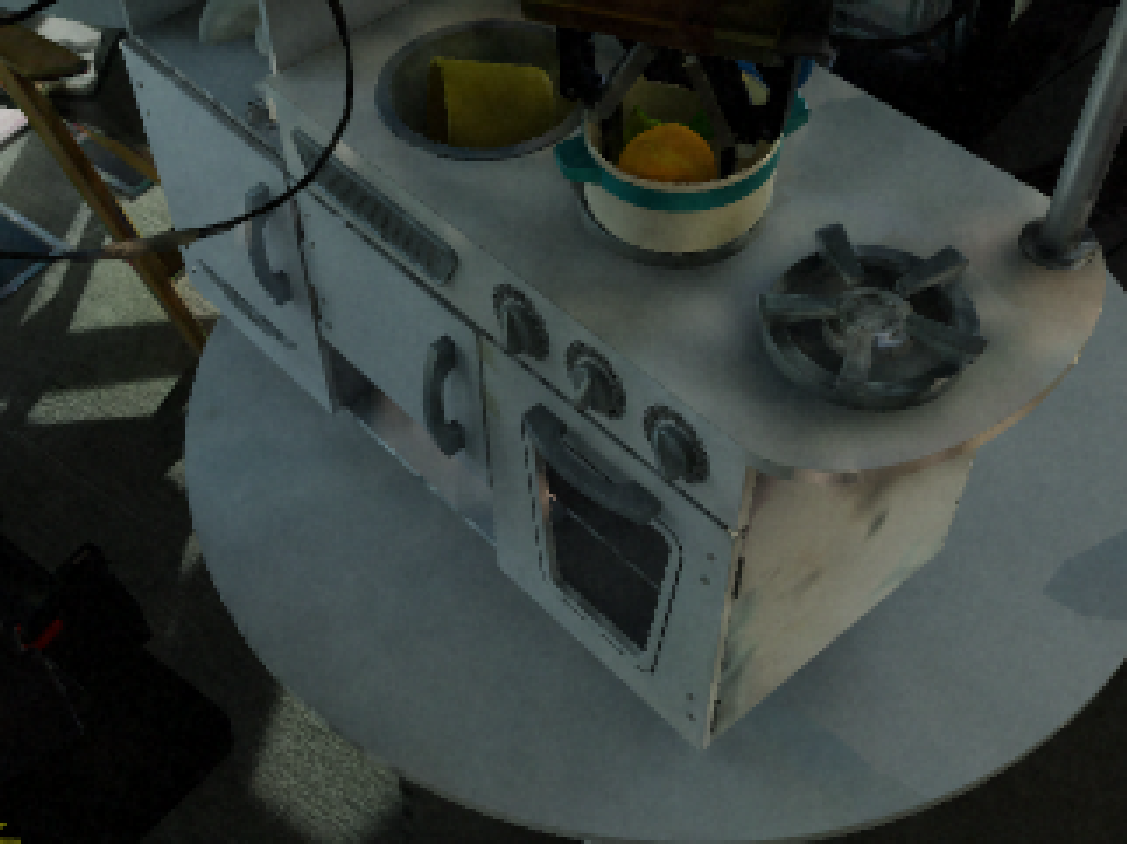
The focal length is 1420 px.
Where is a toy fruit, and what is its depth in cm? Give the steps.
Pixel: (680, 159)
Edges: (627, 147), (713, 158)
Span in the image = sqrt((713 - 627)^2 + (158 - 147)^2) = 87 px
Real span ≈ 5.3 cm
Depth = focal length * real span / span in the image = 1420 * 5.3 / 87 = 86.5 cm
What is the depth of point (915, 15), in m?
2.502
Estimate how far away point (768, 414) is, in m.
0.850
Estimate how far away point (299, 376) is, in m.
1.401
